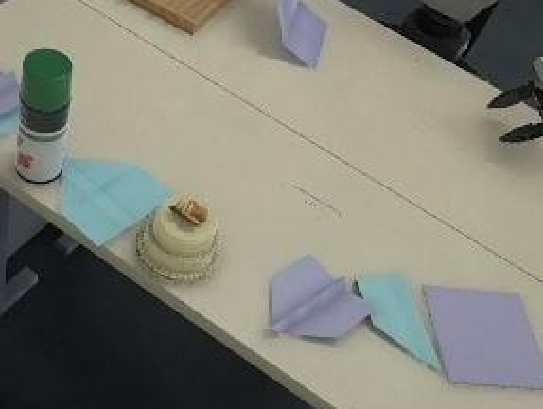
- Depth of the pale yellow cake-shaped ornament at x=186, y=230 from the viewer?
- Approx. 36.4 inches.
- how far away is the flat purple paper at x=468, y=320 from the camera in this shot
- Approx. 41.1 inches.
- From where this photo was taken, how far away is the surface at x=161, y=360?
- Approx. 68.9 inches.
